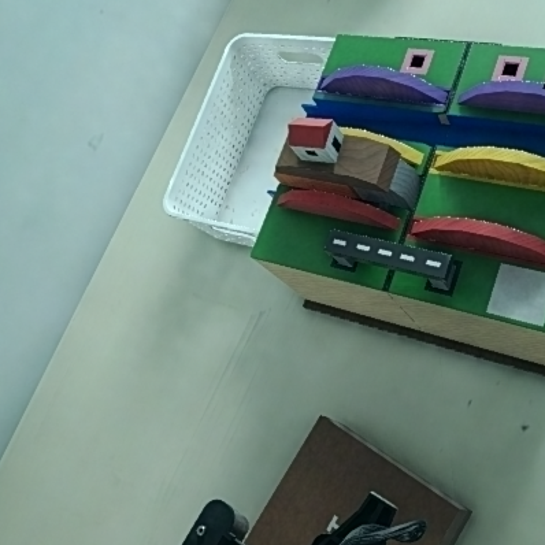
Prompt: Estimate the camera's range to the surface at 274,19.
A) 340.0 centimetres
B) 170.4 centimetres
C) 42.8 centimetres
D) 85.4 centimetres
Response: D) 85.4 centimetres

Prompt: At what distance from the camera does the white basket seen at 258,147 appear?
A) 41.1 centimetres
B) 11.0 centimetres
C) 79.4 centimetres
D) 21.3 centimetres
Response: C) 79.4 centimetres

Prompt: Estimate the distance between the camera and the surface at 495,460.
A) 163.1 centimetres
B) 273.6 centimetres
C) 58.0 centimetres
D) 97.2 centimetres
Response: C) 58.0 centimetres

